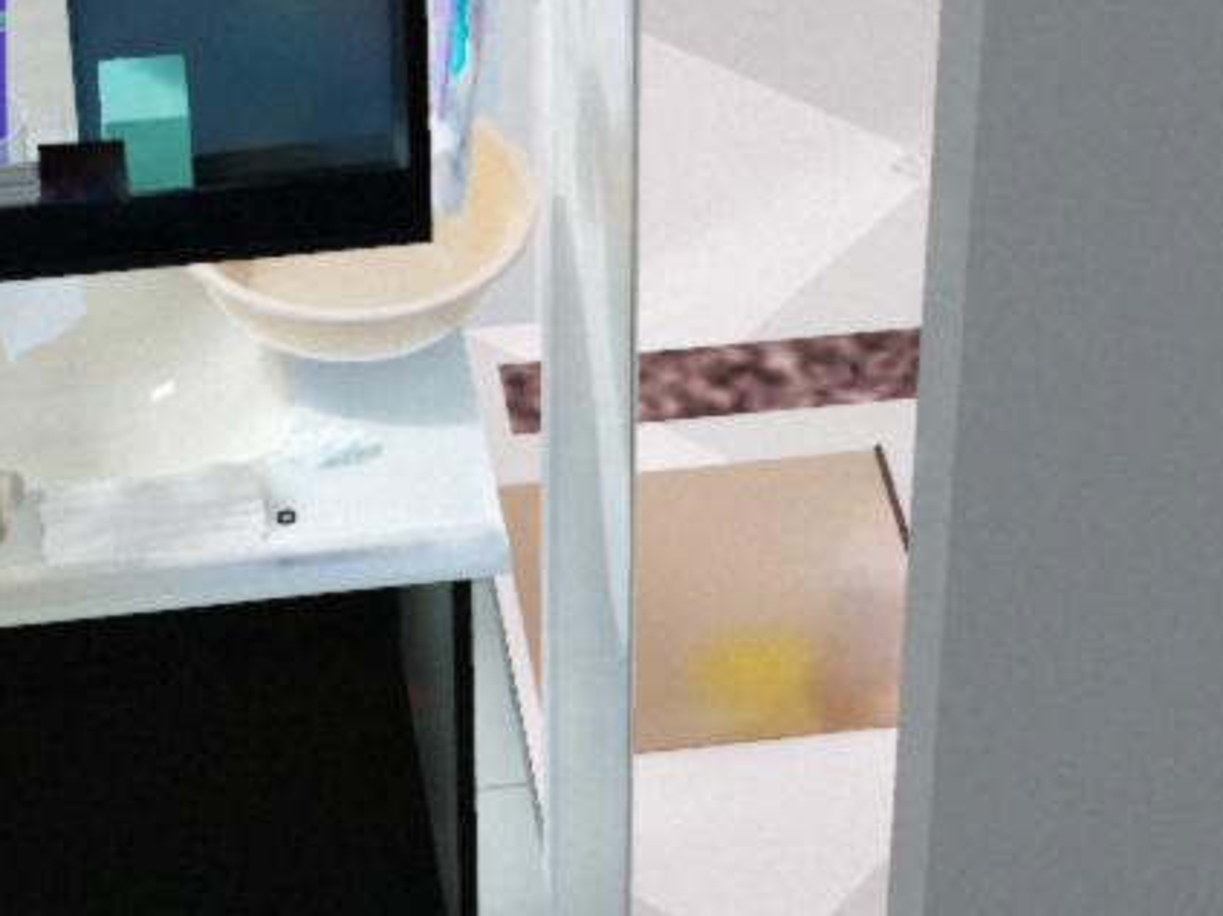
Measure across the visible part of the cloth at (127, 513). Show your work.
Actual size: about 17.1 cm
Opposite edges: (43, 522), (262, 499)
Apparent size = sqrt((262 - 43)^2 + (522 - 499)^2) = 220 px
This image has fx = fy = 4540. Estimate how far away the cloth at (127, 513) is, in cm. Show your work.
Distance = focal length * actual size / apparent size = 4540 * 17.1 / 220 = 352.9 cm
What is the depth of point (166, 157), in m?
3.280
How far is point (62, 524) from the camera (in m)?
3.518
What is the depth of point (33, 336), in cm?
344.1
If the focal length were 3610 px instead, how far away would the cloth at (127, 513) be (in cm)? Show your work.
Distance = focal length * actual size / apparent size = 3610 * 17.1 / 220 = 280.6 cm
